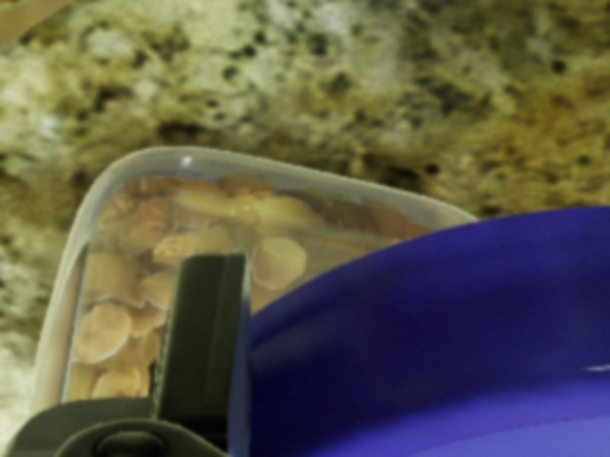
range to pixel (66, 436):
5.0 in
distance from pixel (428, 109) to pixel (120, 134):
3.1 in
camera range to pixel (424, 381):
5.7 in
